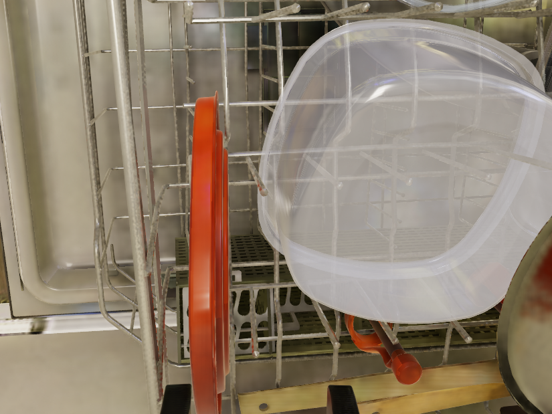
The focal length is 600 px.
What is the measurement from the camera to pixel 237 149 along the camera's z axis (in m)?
0.745

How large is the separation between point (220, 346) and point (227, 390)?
482 millimetres

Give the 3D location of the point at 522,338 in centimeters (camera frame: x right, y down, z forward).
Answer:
(13.9, 7.4, 34.5)

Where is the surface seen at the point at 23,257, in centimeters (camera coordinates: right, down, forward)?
(-30.4, 6.0, 71.4)

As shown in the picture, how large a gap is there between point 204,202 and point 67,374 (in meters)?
0.589

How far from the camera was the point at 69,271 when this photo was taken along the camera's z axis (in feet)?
2.467

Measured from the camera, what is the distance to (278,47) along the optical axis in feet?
1.165

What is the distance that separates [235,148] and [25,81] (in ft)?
0.832

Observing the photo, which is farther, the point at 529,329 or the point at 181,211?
the point at 181,211

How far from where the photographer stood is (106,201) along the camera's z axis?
741mm

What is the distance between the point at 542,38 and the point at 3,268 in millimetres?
814

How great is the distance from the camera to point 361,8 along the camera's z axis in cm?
27.4

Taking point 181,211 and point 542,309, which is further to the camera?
point 181,211

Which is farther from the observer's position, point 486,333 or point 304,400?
point 486,333

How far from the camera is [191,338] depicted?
24.3cm

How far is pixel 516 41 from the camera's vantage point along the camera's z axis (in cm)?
75.3

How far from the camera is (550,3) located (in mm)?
735
